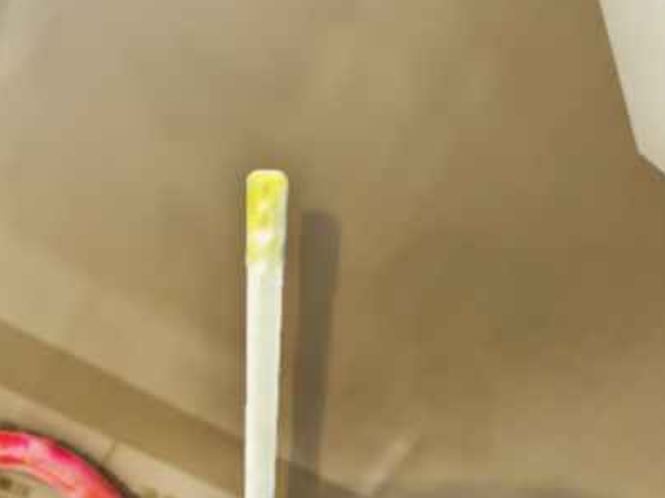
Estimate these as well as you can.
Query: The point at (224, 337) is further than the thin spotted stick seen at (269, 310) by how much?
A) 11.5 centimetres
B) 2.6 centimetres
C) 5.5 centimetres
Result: B
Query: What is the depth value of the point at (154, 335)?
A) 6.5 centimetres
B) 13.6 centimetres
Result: B
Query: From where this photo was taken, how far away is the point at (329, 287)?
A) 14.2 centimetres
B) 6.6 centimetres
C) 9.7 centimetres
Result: A
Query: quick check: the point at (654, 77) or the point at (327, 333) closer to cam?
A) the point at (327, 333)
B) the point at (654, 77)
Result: A
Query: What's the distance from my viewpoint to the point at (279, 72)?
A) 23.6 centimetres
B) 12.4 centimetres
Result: B
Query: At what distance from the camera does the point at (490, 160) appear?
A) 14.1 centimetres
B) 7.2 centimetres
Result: A
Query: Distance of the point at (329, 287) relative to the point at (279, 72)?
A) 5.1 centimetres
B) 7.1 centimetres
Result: A
